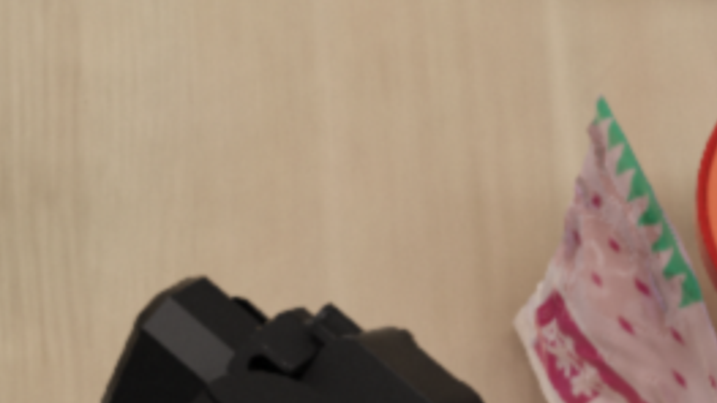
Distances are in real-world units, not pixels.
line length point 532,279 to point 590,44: 0.10 meters.
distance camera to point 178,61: 1.57 meters.
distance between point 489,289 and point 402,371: 0.32 meters.
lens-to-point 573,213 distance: 1.37 meters.
